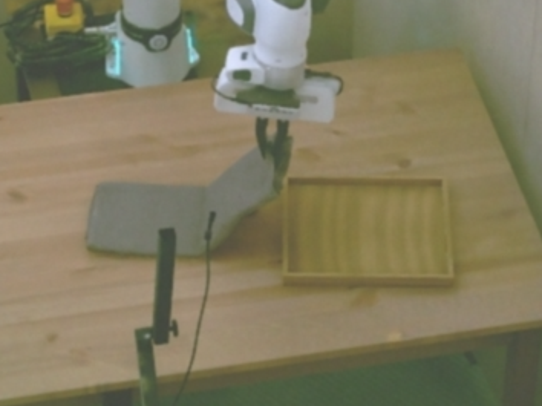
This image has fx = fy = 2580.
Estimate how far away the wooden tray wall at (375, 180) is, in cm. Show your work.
Actual span: about 27.4 cm
Edges: (288, 179), (442, 181)
Span in the image = sqrt((442 - 288)^2 + (181 - 179)^2) = 154 px
Depth = focal length * actual span / span in the image = 2580 * 27.4 / 154 = 459.0 cm
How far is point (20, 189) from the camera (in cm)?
458.7
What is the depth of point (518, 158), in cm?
476.4
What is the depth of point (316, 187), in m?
4.581
